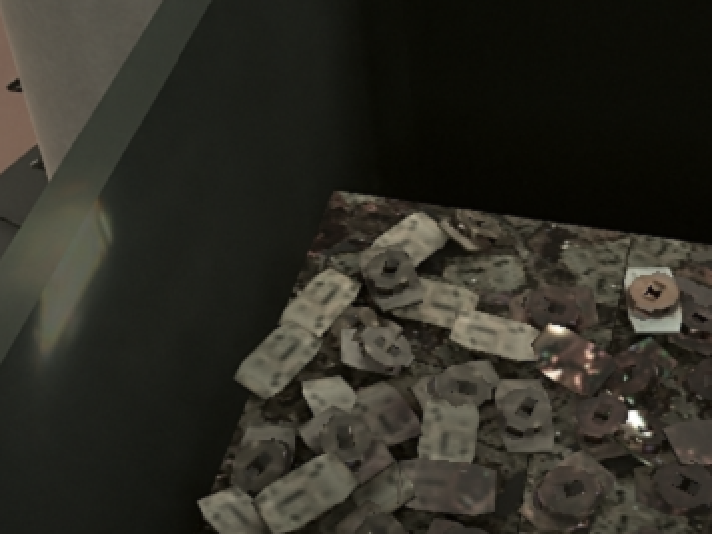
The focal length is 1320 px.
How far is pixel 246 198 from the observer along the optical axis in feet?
1.60

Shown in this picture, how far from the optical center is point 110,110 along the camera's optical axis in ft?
1.33

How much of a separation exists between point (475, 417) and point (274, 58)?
0.540ft

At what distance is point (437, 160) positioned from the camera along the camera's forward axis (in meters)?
0.67

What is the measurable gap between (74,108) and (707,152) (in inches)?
16.79

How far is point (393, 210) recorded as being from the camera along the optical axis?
19.94 inches

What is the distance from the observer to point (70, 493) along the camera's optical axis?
0.37m

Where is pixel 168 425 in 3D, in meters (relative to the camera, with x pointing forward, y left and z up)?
(0.436, 0.062, -0.052)

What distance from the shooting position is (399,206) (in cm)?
50.8

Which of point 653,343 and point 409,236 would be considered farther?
point 409,236

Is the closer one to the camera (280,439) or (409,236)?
(280,439)

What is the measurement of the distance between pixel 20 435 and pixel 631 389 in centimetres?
19.8

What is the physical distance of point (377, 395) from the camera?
17.18 inches

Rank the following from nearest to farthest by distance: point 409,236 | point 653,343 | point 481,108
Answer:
1. point 653,343
2. point 409,236
3. point 481,108

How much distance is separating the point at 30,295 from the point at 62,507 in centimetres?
6.3

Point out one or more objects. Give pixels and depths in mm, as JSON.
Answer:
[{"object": "small rectangular plate", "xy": [369, 463], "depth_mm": 410}]

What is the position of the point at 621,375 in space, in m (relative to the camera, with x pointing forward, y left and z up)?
(0.437, -0.089, -0.036)

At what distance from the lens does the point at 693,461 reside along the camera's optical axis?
40.6 cm
